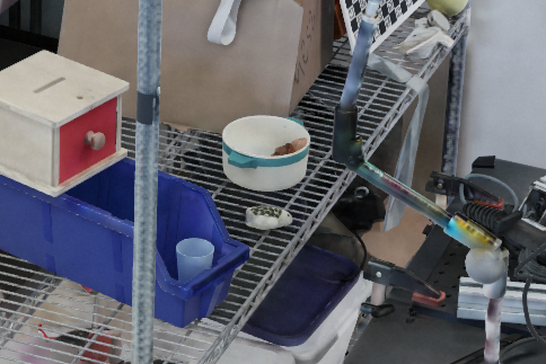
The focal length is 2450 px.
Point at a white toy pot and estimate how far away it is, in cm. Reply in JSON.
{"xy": [281, 174], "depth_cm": 344.9}
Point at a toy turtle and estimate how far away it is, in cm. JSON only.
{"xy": [270, 214], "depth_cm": 335.6}
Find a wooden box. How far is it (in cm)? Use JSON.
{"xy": [18, 111], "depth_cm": 312.9}
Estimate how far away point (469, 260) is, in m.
2.829
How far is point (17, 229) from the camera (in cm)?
323.6
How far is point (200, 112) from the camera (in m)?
3.614
